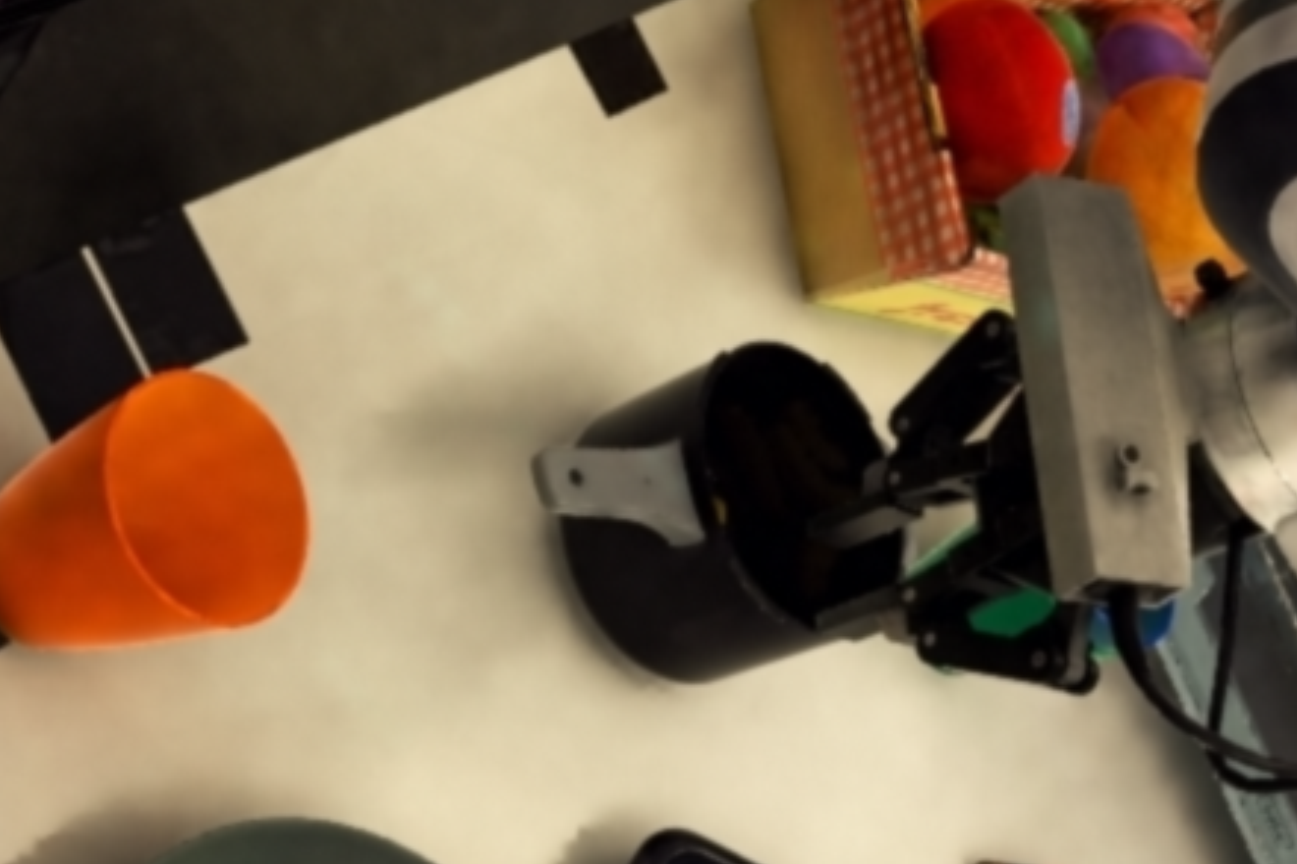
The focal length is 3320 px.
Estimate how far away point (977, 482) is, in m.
1.124
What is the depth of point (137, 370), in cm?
107.2
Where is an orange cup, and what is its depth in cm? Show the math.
Pixel: (101, 526)
Edge pixels: (110, 404), (158, 642)
Apparent size = sqrt((158 - 110)^2 + (642 - 404)^2) = 243 px
Real size ≈ 7.1 cm
Distance = focal length * real size / apparent size = 3320 * 7.1 / 243 = 97.0 cm
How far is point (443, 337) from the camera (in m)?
1.199
